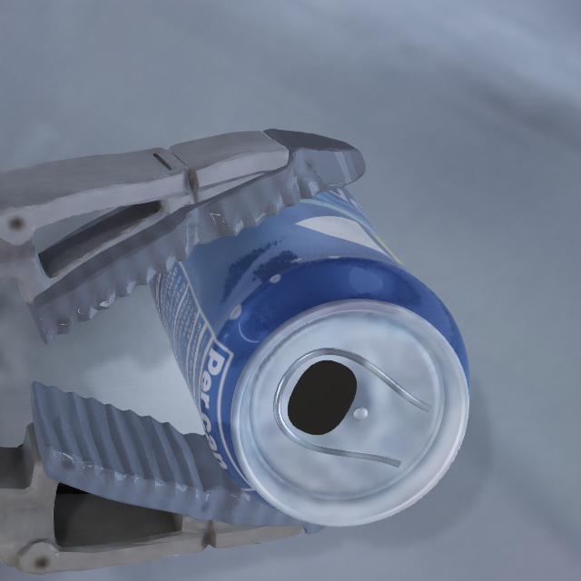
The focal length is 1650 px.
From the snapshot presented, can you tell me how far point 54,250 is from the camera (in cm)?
40.7

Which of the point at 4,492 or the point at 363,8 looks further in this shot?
the point at 363,8

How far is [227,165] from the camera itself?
0.390 m

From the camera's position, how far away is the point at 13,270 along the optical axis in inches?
15.15

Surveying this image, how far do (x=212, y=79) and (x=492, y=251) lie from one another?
107 mm

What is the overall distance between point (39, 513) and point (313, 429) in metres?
0.076

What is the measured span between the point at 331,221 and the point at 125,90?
153 millimetres

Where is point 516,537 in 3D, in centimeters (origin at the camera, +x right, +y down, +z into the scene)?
(7.1, 7.8, 52.1)

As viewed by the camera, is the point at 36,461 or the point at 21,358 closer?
the point at 36,461

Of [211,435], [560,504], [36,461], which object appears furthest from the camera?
[560,504]

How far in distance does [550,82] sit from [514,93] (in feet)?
0.040

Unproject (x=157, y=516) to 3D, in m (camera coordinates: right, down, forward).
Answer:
(-0.034, 0.058, 0.423)

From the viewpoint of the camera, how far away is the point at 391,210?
532mm

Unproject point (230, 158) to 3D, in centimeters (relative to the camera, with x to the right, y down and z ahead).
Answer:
(-1.4, -3.1, 39.1)

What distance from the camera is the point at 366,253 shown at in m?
0.381

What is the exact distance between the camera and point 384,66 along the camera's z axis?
1.761ft

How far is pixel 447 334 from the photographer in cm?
37.6

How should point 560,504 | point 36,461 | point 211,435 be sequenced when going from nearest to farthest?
point 211,435
point 36,461
point 560,504

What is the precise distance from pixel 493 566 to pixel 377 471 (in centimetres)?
15.5

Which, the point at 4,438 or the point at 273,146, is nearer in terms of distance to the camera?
the point at 273,146

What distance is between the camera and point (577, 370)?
0.525 m

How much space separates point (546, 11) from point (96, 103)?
14.9 cm

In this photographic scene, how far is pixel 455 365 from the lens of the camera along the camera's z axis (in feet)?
1.211
